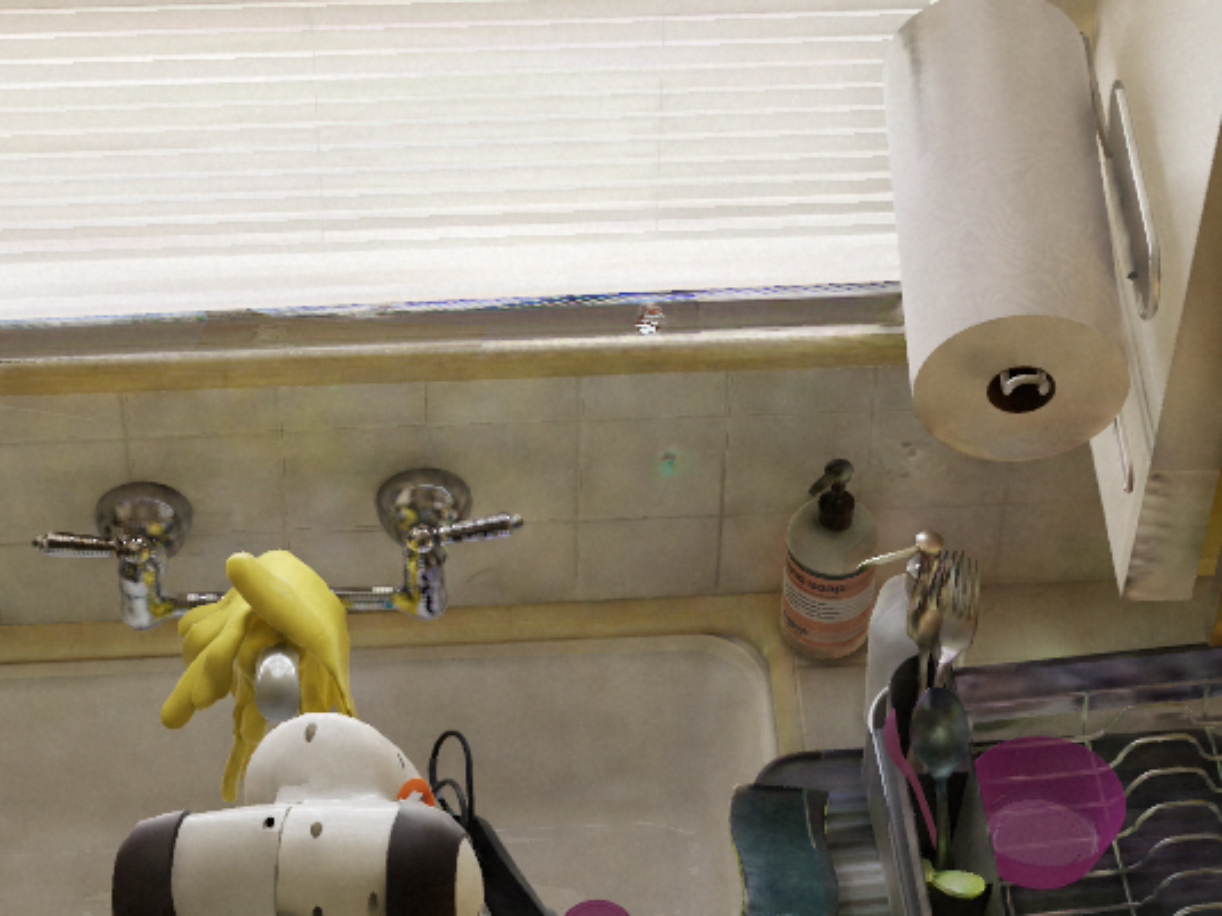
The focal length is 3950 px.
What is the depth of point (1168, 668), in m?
2.893
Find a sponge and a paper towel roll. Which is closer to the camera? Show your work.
Sponge: at (802, 873), depth ≈ 279.9 cm
Paper towel roll: at (1001, 145), depth ≈ 242.9 cm
Depths: 242.9 < 279.9
Closer to the camera: paper towel roll
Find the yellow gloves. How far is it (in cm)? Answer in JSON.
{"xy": [208, 643], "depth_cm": 279.4}
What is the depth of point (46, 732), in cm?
304.2
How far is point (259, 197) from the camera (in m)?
2.690
